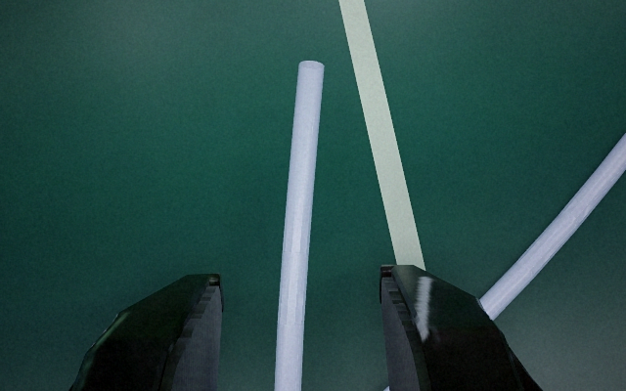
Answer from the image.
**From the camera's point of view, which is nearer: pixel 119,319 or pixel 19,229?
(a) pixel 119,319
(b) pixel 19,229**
(a)

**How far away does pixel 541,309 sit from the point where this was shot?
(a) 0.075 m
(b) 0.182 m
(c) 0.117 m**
(c)

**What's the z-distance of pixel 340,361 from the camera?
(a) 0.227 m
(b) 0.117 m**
(b)

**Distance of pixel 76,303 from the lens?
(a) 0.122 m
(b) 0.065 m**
(a)

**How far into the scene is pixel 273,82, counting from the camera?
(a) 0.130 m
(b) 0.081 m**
(a)

